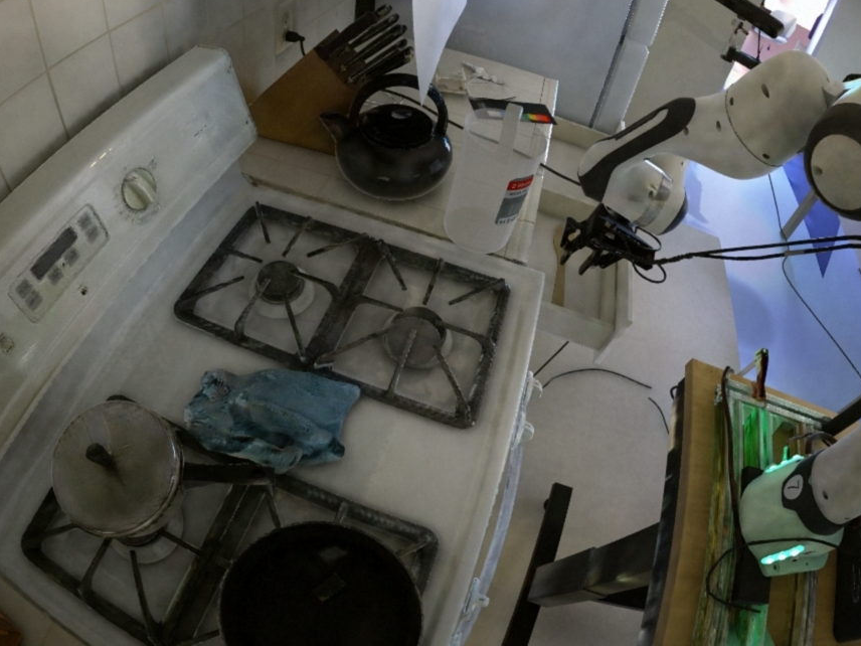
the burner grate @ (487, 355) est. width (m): 0.231
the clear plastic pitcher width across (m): 0.116
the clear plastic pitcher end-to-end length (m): 0.247
